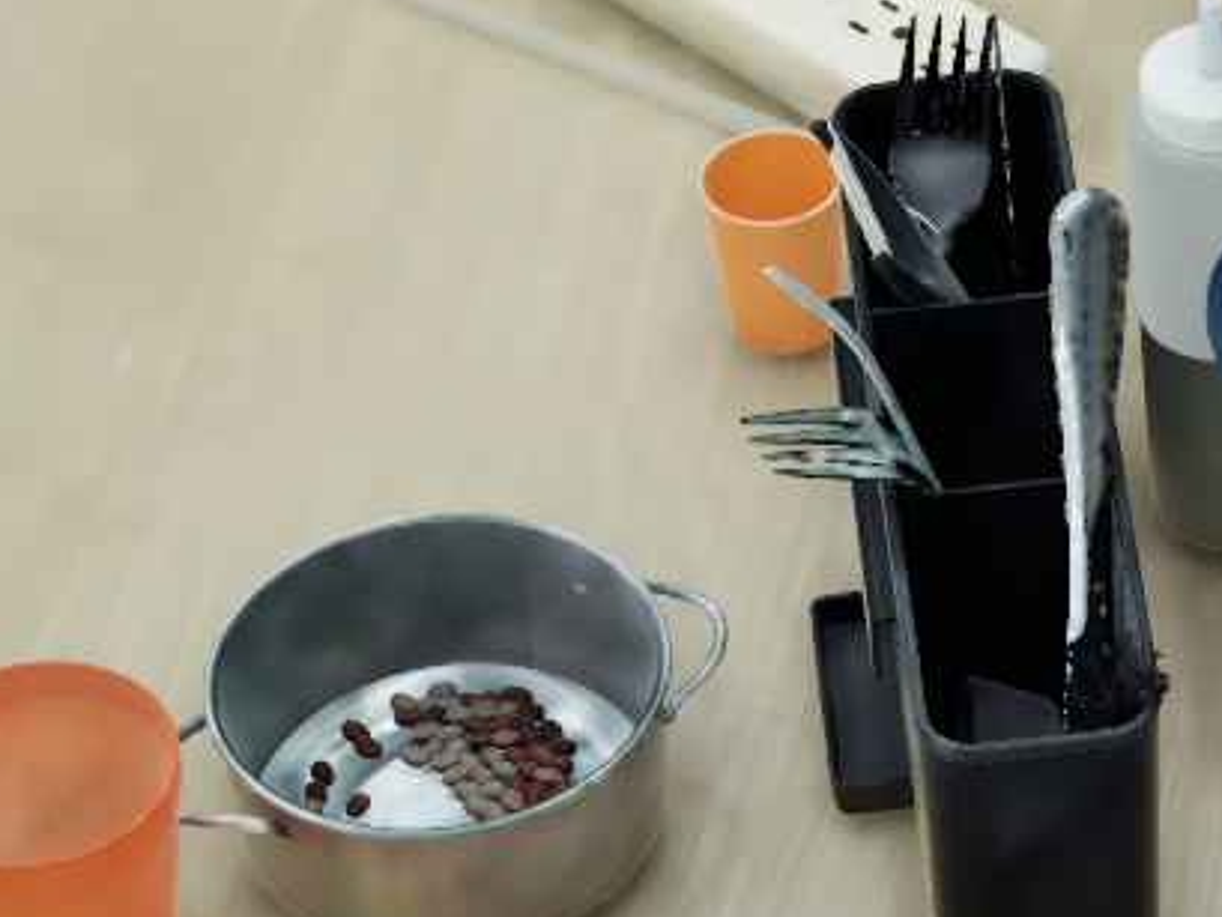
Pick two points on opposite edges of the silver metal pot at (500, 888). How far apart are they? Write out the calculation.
True size ≈ 12.6 cm
Edges: (217, 636), (659, 819)
Apparent size = √((659 − 217)² + (819 − 636)²) = 478 px
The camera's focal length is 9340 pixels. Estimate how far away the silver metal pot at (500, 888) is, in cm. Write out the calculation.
Depth = focal length × true size / apparent size = 9340 × 12.6 / 478 = 246.2 cm
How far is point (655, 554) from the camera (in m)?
2.535
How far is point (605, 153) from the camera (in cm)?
266.0
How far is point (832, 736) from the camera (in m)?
2.463
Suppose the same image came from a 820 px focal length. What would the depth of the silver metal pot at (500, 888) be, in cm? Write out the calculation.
Depth = focal length × true size / apparent size = 820 × 12.6 / 478 = 21.6 cm
